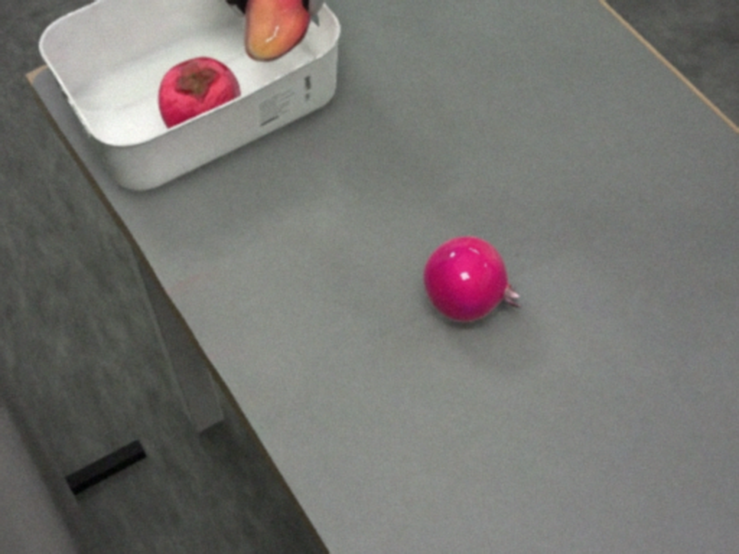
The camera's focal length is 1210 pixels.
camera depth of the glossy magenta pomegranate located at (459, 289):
110 centimetres
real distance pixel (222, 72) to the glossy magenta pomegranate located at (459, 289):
37 centimetres
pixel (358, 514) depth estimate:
105 centimetres
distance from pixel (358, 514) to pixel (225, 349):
21 centimetres
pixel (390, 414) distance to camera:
110 centimetres
